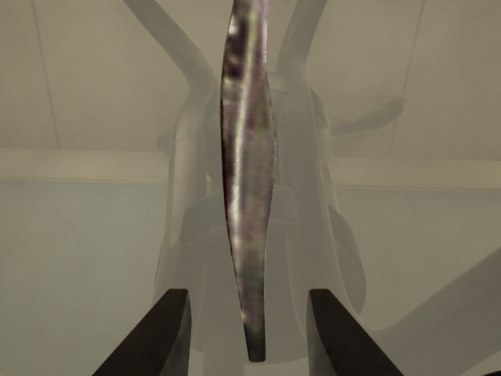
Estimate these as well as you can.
Prompt: How much left-right adjustment before the fingers are lined up with the point at x=238, y=206? Report lengths in centimetres. Format: JSON Use signs: + is right.
Response: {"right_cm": -0.2}

Prompt: Along the gripper's pointing direction, how far is the fingertip plane from the point at x=251, y=89? Report lengths in centimetres. Format: JSON
Response: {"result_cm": 1.1}

Prompt: Is my end effector aligned on the point at x=239, y=117 inside 1.6 centimeters? Format: JSON
Response: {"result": false}

Prompt: Does the direction the gripper faces take it within 2 centimeters of the point at x=251, y=89? Format: JSON
Response: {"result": false}

